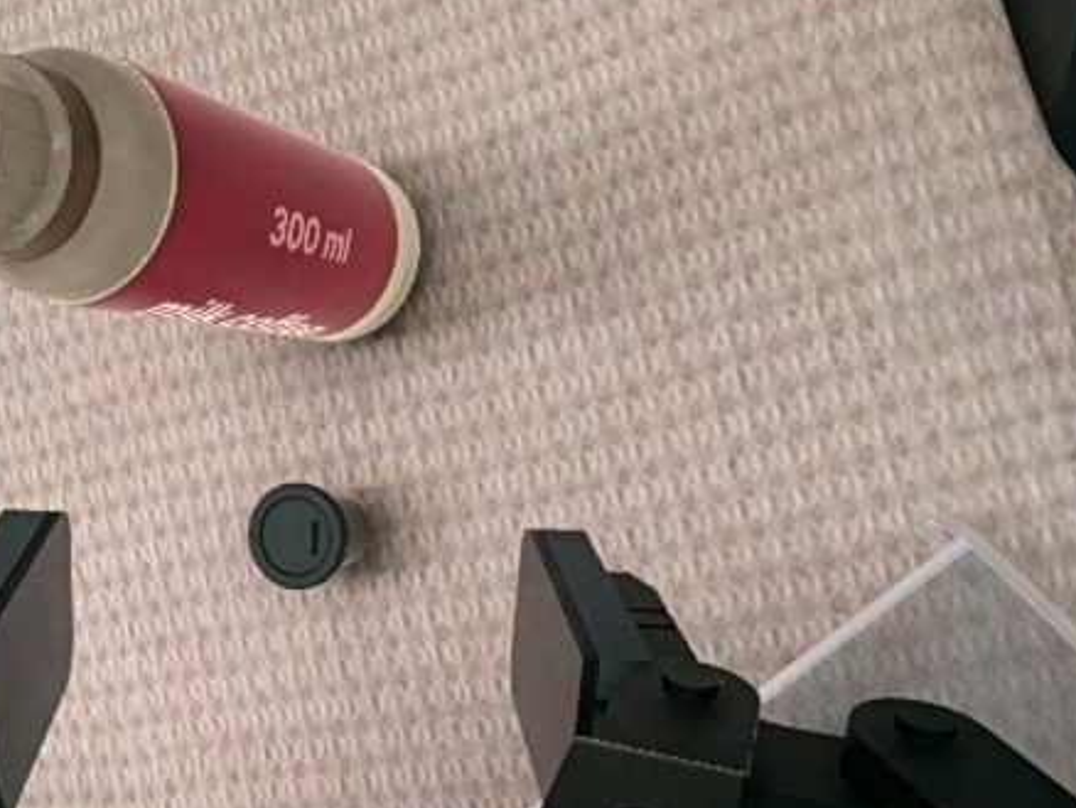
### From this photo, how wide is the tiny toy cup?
roughly 34 mm

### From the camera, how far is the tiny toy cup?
roughly 374 mm

